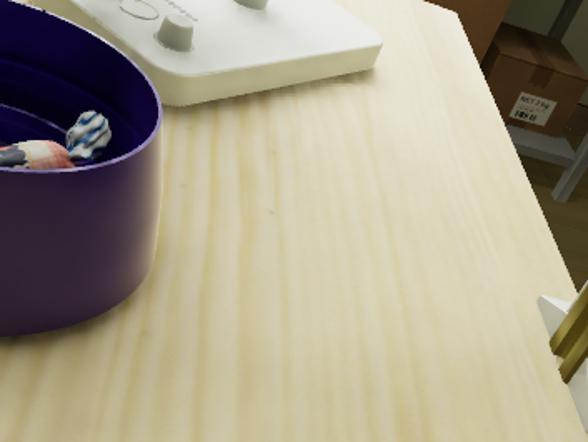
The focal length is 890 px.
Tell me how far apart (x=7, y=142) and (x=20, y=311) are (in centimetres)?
7.6

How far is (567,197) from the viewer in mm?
2102

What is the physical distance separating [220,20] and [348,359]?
0.555 ft

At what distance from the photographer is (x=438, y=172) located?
351 mm

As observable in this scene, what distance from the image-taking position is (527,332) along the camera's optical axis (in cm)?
28.0

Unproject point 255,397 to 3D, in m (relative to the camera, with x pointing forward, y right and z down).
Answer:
(0.218, -0.009, 0.044)

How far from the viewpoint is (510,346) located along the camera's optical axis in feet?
0.889

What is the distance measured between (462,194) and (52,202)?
18.7cm

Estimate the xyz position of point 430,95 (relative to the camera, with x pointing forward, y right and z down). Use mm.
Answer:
(410, 64, -57)

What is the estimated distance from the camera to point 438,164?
356 millimetres

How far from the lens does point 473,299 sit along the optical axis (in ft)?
0.937

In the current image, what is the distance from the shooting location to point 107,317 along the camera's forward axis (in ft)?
0.738

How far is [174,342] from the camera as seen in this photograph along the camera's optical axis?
225 millimetres

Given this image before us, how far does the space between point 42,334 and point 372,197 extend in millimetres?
139

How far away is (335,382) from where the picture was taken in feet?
0.760

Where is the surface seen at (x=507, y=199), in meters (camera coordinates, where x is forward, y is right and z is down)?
(0.352, 0.086, -0.009)

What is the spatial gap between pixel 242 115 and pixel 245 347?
0.123 m
